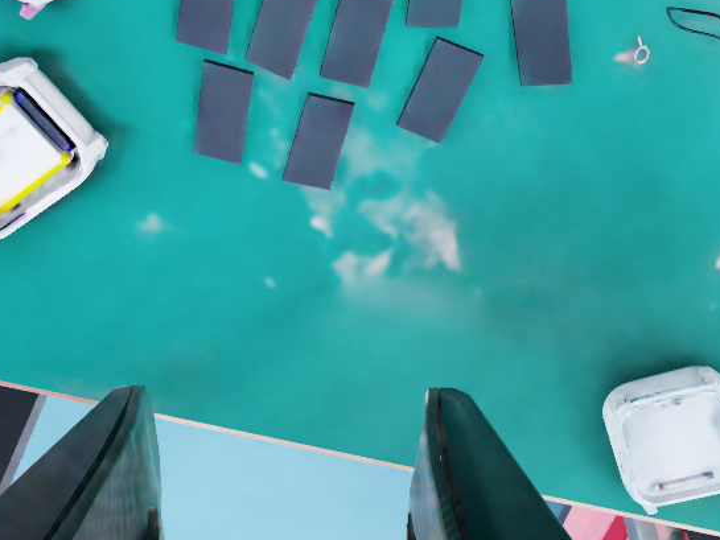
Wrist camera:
- How much farther into the scene does the point at [180, 452] lie than the point at [411, 194]? Give it in cm. Return JSON.
- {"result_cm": 105.0}
- Of the two, the point at [407, 448] and the point at [198, 205], which one is farther back? Return JSON.
- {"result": "point at [407, 448]"}
- How far does the camera sit from the empty white watch case seen at [671, 452]? Give it in cm. Return JSON.
- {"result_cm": 30.4}
